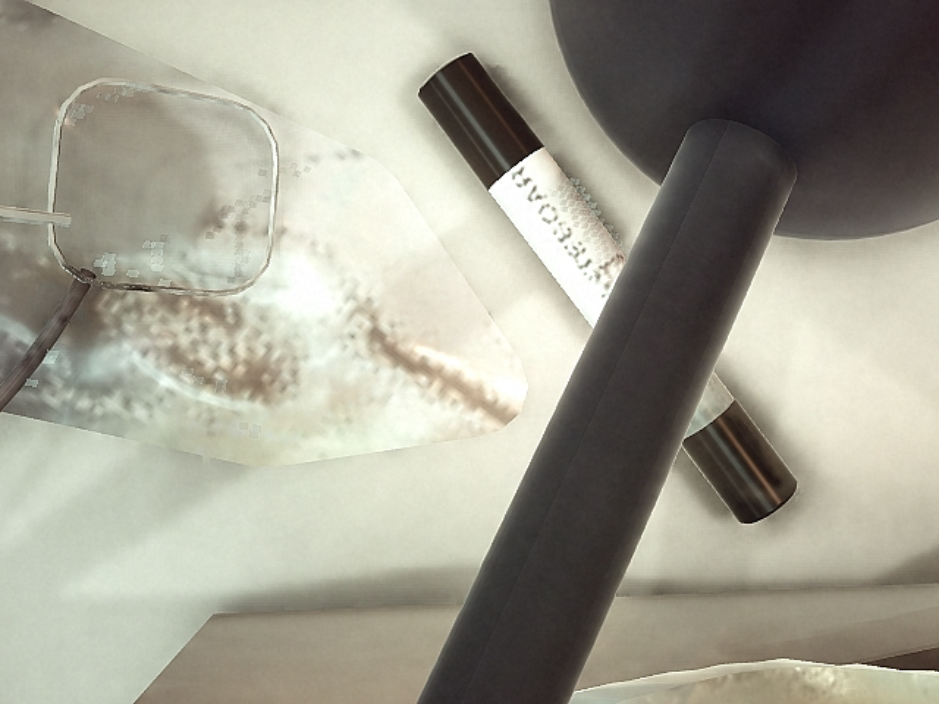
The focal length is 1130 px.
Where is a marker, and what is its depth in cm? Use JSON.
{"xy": [477, 125], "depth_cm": 27.2}
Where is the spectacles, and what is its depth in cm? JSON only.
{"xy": [132, 167], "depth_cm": 25.2}
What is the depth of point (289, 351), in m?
0.279
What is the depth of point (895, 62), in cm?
20.0
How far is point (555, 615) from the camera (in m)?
0.135
